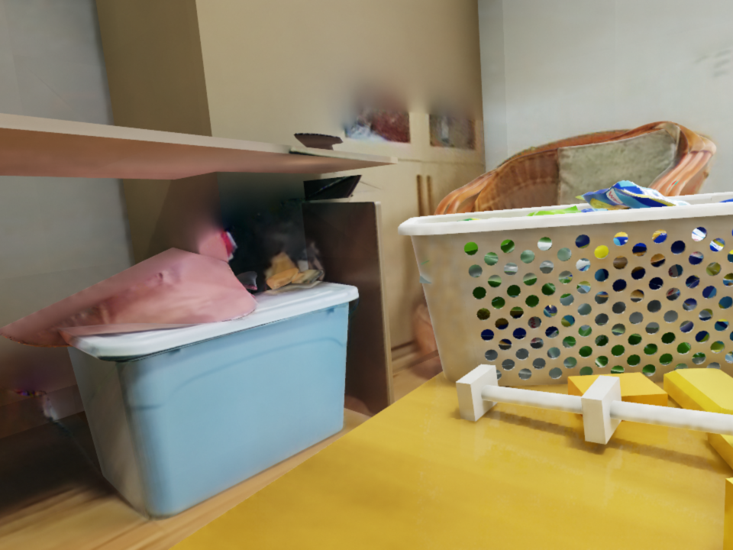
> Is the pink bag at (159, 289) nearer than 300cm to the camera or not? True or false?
True
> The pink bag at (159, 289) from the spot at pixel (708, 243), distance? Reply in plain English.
From the pink bag at (159, 289) to the spot at pixel (708, 243) it is 119.9cm.
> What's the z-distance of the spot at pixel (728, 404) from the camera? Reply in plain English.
The spot at pixel (728, 404) lies at roughly 23.9cm from the camera.
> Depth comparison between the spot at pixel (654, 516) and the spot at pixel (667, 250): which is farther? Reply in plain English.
For the spot at pixel (654, 516) versus the spot at pixel (667, 250), the deeper object is the spot at pixel (667, 250).
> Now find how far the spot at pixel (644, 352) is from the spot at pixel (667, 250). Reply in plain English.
From the spot at pixel (667, 250) to the spot at pixel (644, 352) it is 7.2cm.
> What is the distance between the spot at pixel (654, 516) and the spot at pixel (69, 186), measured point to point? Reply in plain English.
The spot at pixel (69, 186) lies at a distance from the spot at pixel (654, 516) of about 183.0cm.
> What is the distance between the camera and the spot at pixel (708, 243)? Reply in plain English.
The camera sees the spot at pixel (708, 243) at a depth of 27.7cm.
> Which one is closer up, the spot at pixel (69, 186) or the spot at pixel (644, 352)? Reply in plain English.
Of the two, the spot at pixel (69, 186) and the spot at pixel (644, 352), the one nearest the camera is the spot at pixel (644, 352).
